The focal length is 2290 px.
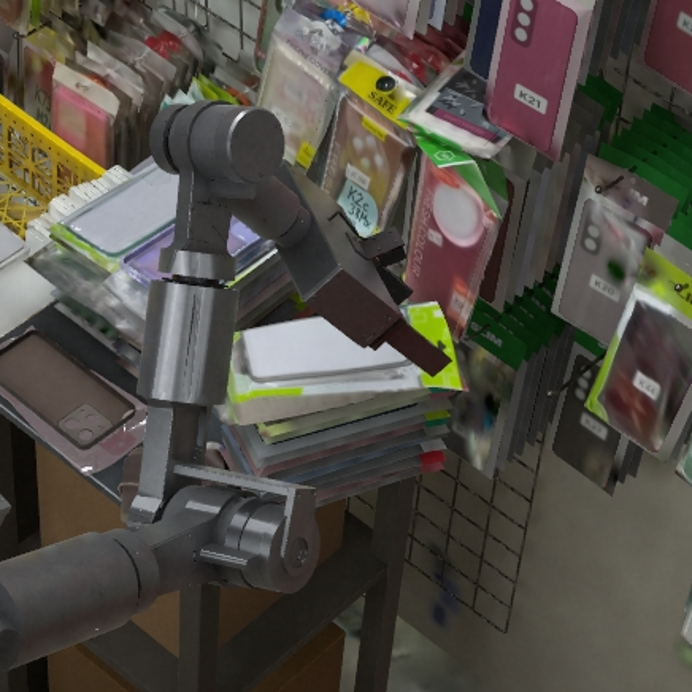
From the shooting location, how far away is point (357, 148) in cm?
230.2

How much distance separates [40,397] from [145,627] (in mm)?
337

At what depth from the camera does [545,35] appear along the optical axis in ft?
6.73

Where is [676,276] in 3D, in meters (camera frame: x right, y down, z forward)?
(0.304, -0.064, 2.101)

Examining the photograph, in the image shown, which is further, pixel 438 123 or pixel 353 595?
pixel 353 595

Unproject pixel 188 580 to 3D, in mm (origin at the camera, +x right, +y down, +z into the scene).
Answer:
(-120, 178, 1741)

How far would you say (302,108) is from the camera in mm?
2356

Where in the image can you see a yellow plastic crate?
(19, 123)

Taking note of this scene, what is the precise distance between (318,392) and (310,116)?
0.33m

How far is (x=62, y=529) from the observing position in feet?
8.38

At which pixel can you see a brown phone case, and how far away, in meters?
[29,383], 2.358 meters

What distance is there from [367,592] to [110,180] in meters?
0.57

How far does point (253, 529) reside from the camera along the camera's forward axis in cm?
174.5

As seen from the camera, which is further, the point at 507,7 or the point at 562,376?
the point at 562,376

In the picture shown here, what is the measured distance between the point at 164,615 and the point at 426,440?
40.6 cm

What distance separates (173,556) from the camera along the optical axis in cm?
172.3

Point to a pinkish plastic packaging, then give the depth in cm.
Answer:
[102,451], 230.6 cm

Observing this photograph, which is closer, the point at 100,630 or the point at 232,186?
the point at 100,630

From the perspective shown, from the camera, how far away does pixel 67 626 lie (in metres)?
1.61

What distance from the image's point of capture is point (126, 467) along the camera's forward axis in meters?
2.27
